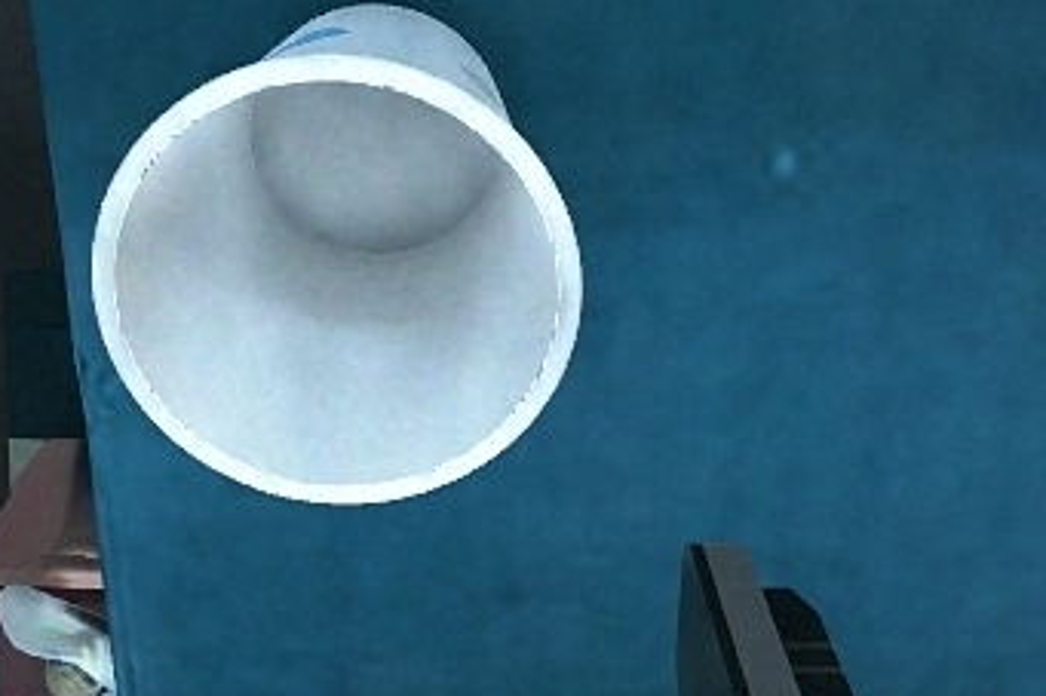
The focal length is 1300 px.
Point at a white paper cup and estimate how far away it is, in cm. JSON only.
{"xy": [394, 262], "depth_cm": 27.4}
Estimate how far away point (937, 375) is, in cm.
29.3
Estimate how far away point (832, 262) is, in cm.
28.4
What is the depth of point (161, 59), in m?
0.270
